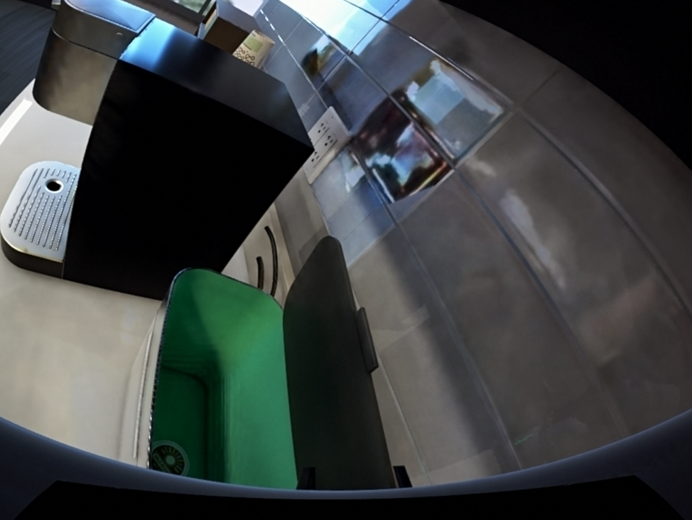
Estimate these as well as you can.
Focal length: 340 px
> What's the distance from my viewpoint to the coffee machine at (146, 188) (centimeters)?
32.1 centimetres.
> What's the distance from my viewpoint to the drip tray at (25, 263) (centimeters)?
31.7 centimetres.
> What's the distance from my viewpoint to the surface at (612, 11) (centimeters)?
14.4 centimetres.
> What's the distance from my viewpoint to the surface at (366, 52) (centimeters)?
57.2 centimetres.
